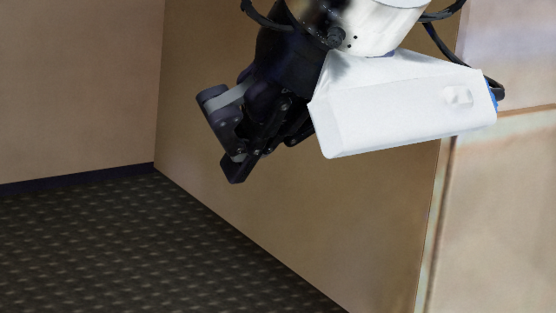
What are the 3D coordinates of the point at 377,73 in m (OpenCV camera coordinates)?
(0.062, -0.051, 0.810)

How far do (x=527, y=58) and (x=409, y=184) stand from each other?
18.1 centimetres

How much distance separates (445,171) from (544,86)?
14.8cm

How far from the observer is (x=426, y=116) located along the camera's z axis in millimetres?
812

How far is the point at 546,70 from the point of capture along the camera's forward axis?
1.374 m

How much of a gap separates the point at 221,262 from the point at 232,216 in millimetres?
84

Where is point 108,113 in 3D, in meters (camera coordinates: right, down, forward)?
(-0.232, -0.059, 1.786)

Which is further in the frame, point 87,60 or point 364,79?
point 87,60

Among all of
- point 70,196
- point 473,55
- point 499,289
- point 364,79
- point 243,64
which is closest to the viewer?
point 364,79

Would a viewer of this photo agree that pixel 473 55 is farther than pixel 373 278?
No

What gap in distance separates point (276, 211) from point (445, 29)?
395 mm

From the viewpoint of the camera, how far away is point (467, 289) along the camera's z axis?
4.667ft

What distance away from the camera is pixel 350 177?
147.6 cm

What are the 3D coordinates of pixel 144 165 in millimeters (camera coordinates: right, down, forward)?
(-204, 14, 1999)

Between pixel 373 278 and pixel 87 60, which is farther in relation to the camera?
pixel 87 60

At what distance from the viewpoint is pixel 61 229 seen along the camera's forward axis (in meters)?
1.795

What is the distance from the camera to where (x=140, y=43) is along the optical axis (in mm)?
1775

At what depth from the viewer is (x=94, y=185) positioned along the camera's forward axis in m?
1.945

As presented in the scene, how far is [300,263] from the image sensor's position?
1.582 m

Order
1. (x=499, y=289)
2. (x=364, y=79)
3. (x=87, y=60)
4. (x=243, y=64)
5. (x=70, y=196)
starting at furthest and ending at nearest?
(x=70, y=196)
(x=87, y=60)
(x=243, y=64)
(x=499, y=289)
(x=364, y=79)

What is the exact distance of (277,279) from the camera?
67.69 inches

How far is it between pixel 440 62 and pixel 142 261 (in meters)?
0.949

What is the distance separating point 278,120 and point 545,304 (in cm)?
71.9
